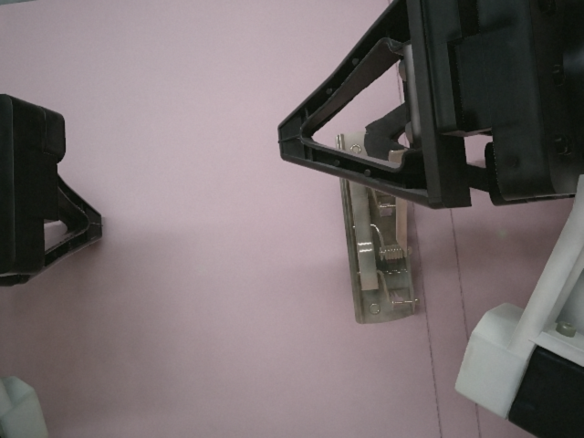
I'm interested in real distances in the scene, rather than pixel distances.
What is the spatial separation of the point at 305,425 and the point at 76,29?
25.1 centimetres

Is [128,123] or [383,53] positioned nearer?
[383,53]

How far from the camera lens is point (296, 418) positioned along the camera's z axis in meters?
0.292

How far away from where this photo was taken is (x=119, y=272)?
12.16 inches

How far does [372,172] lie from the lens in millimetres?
189

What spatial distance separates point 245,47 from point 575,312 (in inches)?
8.52

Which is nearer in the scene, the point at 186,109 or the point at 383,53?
the point at 383,53

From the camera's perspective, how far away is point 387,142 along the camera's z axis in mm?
265

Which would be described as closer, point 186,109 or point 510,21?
point 510,21

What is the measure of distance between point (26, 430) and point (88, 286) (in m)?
0.092

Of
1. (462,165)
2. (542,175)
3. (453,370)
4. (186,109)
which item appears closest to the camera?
(542,175)

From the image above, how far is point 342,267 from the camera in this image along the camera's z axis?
0.985ft

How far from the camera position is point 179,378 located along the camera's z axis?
0.299 m

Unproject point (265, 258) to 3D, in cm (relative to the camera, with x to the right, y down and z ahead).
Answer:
(-1.4, 2.1, 30.4)

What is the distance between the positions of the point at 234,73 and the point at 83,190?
0.105 meters

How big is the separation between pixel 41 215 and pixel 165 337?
11.5 cm

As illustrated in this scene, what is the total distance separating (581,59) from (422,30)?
1.74 inches

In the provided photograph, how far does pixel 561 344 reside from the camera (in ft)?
0.579

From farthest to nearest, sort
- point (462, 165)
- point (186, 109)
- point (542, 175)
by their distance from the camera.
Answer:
1. point (186, 109)
2. point (462, 165)
3. point (542, 175)

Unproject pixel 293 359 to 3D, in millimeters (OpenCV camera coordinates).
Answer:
(1, 72, 296)

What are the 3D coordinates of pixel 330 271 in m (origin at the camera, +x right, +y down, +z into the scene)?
(0.020, 0.027, 0.301)

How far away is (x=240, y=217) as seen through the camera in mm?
308

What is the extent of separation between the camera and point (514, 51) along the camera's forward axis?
14.9 cm
